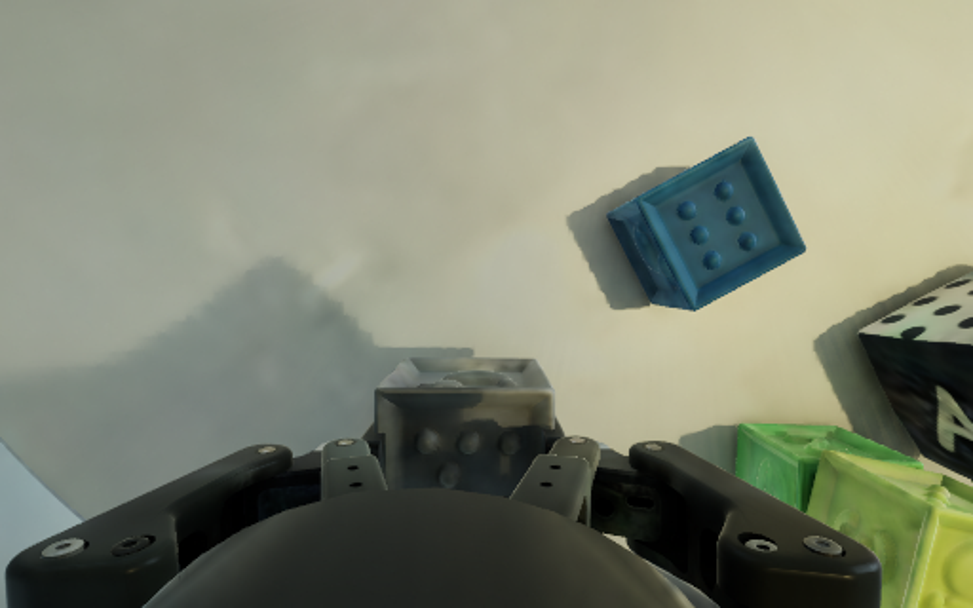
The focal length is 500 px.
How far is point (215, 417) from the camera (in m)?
0.268
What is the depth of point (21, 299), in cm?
26.4
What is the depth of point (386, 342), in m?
0.266
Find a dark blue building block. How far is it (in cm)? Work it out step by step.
Position in the image: (732, 209)
Edges: (635, 270), (780, 192)
Size in the image = sqrt((780 - 635)^2 + (270 - 192)^2) = 165 px
Actual size ≈ 7.4 cm
Depth = focal length * actual size / size in the image = 500 * 7.4 / 165 = 22.4 cm
